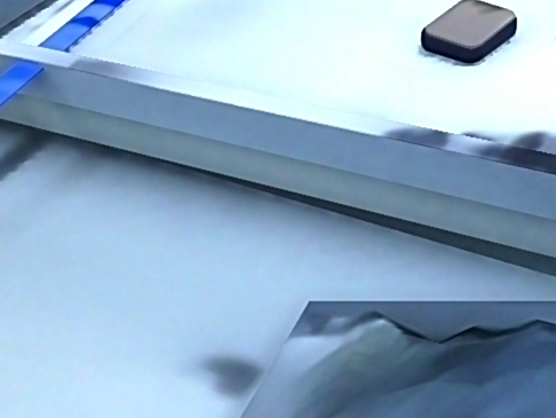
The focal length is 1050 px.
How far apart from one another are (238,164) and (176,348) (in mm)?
124

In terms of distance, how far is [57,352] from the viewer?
1.633 feet

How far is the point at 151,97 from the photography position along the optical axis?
0.571 metres

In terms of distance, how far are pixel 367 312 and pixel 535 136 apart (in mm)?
118

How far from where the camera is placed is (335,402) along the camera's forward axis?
0.421 m

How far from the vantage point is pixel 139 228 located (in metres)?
0.567

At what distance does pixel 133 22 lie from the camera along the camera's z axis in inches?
25.23

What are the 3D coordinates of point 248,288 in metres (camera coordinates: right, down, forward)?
(-0.014, 0.039, 0.517)

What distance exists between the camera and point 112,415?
461 mm

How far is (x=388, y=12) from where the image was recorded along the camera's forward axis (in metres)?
0.613

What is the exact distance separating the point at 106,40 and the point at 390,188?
0.674 ft

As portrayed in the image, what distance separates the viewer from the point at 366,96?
21.38 inches

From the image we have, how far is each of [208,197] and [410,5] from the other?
0.163 m

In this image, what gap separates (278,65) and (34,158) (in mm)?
162

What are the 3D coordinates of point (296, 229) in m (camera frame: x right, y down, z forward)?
(0.010, 0.011, 0.549)

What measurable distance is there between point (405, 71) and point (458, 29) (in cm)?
3.6

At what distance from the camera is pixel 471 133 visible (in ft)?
1.658

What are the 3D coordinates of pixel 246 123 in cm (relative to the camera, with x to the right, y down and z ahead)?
(-1.6, -4.4, 54.4)
